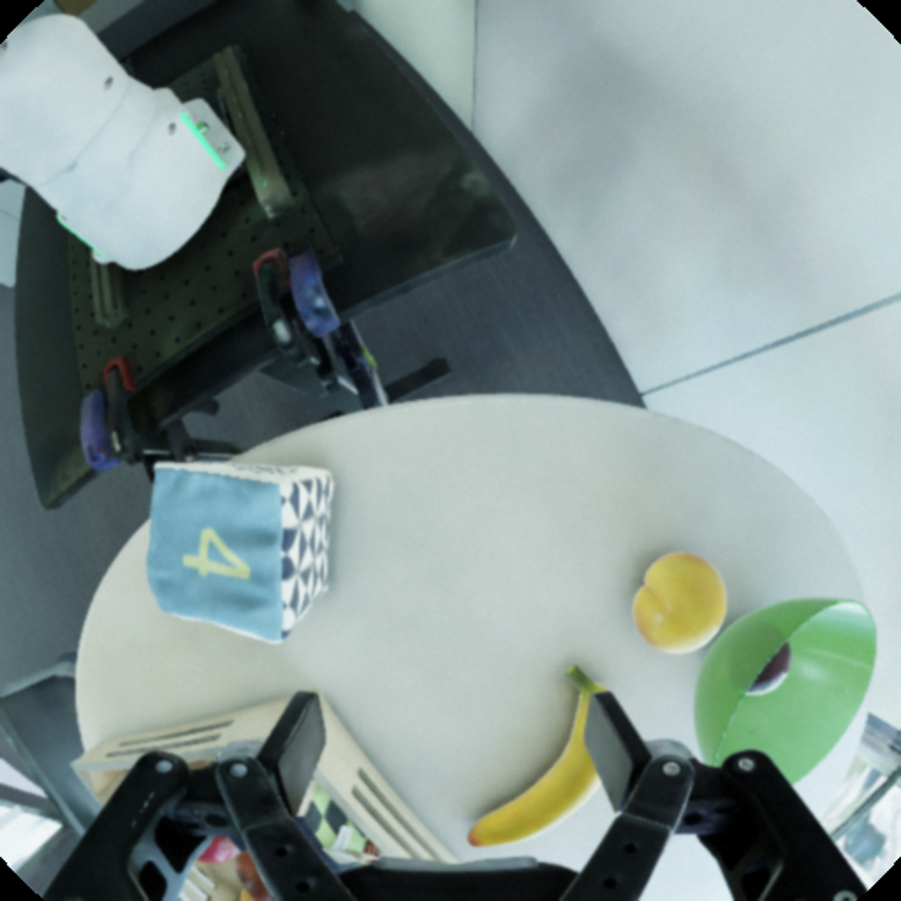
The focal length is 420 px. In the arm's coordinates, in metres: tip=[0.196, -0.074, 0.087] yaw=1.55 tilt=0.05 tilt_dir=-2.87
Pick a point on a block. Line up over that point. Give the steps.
Block: at (201, 564)
Where the gripper would land: (455, 593)
Error right in the picture ≈ -0.119 m
Error up in the picture ≈ 0.033 m
Picture right, in the arm's axes = (cos(yaw), sin(yaw)) = (cos(1.55), sin(1.55)) = (0.021, 1.000)
Picture up, in the arm's axes = (-sin(yaw), cos(yaw)) = (-1.000, 0.021)
Move = error right × picture right + error up × picture up = -0.119 × (0.021, 1.000) + 0.033 × (-1.000, 0.021) = (-0.035, -0.118) m
Goal = tip + move = (0.196, -0.074) + (-0.035, -0.118) = (0.161, -0.192) m
Length of the move = √((-0.035)² + (-0.118)²) = 0.123 m
Lined up before moving (within 0.02 m)? 0.123 ≥ 0.02, so no
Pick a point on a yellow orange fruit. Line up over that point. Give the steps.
Yellow orange fruit: at (662, 615)
Where the gripper would land: (455, 593)
Error right in the picture ≈ 0.116 m
Error up in the picture ≈ -0.005 m
Picture right, in the arm's axes = (cos(yaw), sin(yaw)) = (cos(1.55), sin(1.55)) = (0.021, 1.000)
Picture up, in the arm's axes = (-sin(yaw), cos(yaw)) = (-1.000, 0.021)
Move = error right × picture right + error up × picture up = 0.116 × (0.021, 1.000) + (-0.005) × (-1.000, 0.021) = (0.007, 0.116) m
Goal = tip + move = (0.196, -0.074) + (0.007, 0.116) = (0.203, 0.042) m
Length of the move = √(0.007² + 0.116²) = 0.116 m
Lined up before moving (within 0.02 m)? 0.116 ≥ 0.02, so no
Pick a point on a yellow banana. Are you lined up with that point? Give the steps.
Yellow banana: at (567, 796)
Where the gripper would land: (455, 593)
Error right in the picture ≈ 0.075 m
Error up in the picture ≈ -0.142 m
Picture right, in the arm's axes = (cos(yaw), sin(yaw)) = (cos(1.55), sin(1.55)) = (0.021, 1.000)
Picture up, in the arm's axes = (-sin(yaw), cos(yaw)) = (-1.000, 0.021)
Move = error right × picture right + error up × picture up = 0.075 × (0.021, 1.000) + (-0.142) × (-1.000, 0.021) = (0.144, 0.072) m
Goal = tip + move = (0.196, -0.074) + (0.144, 0.072) = (0.340, -0.002) m
Length of the move = √(0.144² + 0.072²) = 0.161 m
Lined up (within 0.02 m)? 0.161 ≥ 0.02, so no
